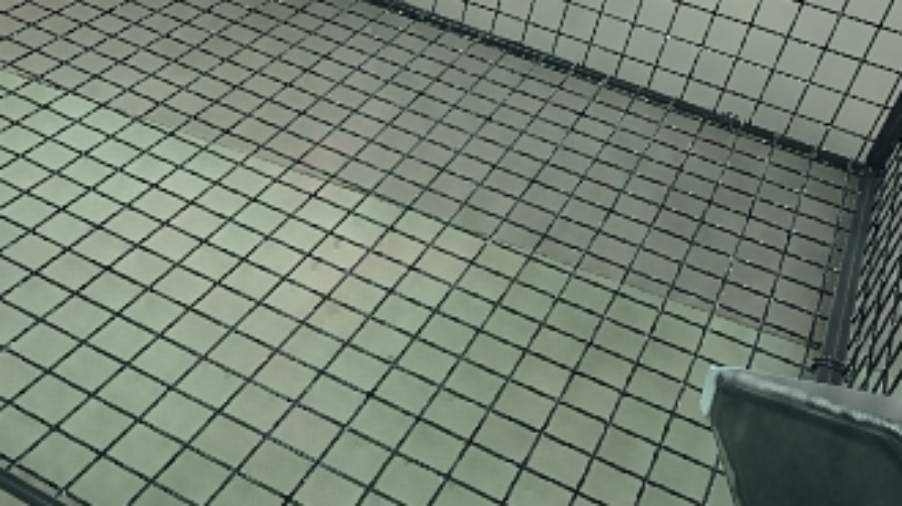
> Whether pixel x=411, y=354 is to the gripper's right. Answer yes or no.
yes
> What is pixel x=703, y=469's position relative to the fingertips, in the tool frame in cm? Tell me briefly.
Pixel x=703, y=469 is 9.1 cm right, 9.9 cm down and 11.0 cm forward.
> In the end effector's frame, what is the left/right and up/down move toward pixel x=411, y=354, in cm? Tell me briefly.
Move the gripper 2.4 cm right and 8.5 cm down.
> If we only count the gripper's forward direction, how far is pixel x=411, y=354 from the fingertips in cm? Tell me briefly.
Around 13.9 cm forward.
